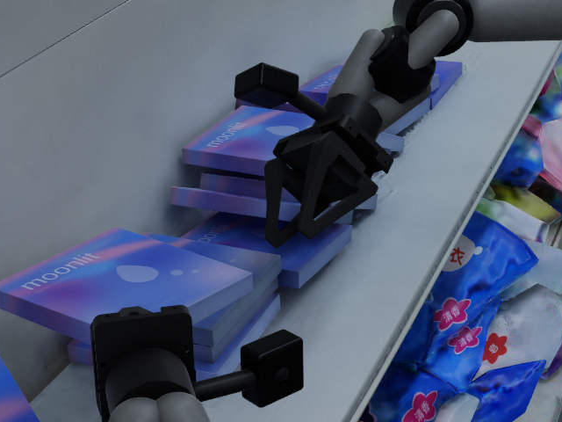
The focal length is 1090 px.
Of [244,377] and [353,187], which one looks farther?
[353,187]

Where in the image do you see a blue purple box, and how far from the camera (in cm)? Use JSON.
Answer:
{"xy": [83, 273], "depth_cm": 89.4}

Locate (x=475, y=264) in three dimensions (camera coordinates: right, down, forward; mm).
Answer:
(300, 82, 1682)

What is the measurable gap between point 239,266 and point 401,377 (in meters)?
0.52

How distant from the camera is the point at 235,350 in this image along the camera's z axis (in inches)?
39.43

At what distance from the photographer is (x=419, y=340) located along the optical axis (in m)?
1.53

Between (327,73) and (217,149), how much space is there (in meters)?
0.42

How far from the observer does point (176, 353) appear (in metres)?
0.74

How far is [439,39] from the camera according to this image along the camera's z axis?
0.97 m

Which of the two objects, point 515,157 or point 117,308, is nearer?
point 117,308

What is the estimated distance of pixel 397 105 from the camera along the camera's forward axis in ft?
3.26

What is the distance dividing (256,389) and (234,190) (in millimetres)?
461

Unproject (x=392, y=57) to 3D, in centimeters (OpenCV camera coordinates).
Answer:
(9.8, -13.6, 96.8)

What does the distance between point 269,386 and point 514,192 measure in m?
1.39

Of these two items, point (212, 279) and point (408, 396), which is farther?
point (408, 396)

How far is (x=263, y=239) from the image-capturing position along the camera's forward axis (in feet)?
3.82

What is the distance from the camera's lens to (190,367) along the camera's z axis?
2.455 feet

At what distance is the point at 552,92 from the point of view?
2.44 meters
